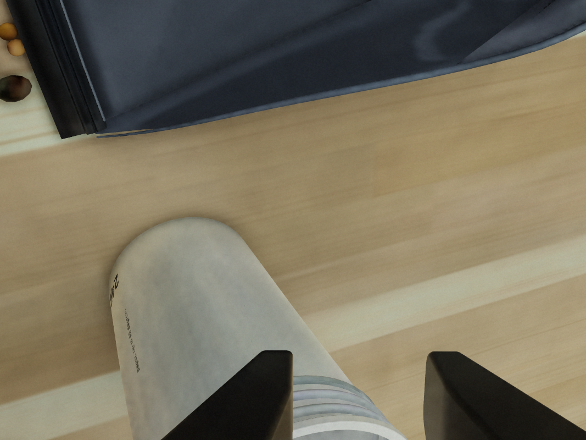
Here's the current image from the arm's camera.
Q: How much distance lies between the bean at (16, 86) and point (89, 83), point to point (meters)? Just the number.
A: 0.021
Q: please estimate depth for the bean at (16, 86)
(in meters) Just the number.
A: 0.250
Q: Between point (306, 79) and point (324, 86), what's the distance (meters)? Just the number.
A: 0.009
Q: which one closer to camera, point (522, 149) or point (324, 86)?
A: point (324, 86)
Q: How far apart, point to point, are point (330, 254) and point (4, 60) (meters)? Just the number.
A: 0.149
Q: Measure the straight-line distance from point (99, 201) to point (522, 149). (in meters) Just the number.
A: 0.174
Q: Now determine: point (330, 254) or point (89, 83), which is farther from the camera?
A: point (330, 254)
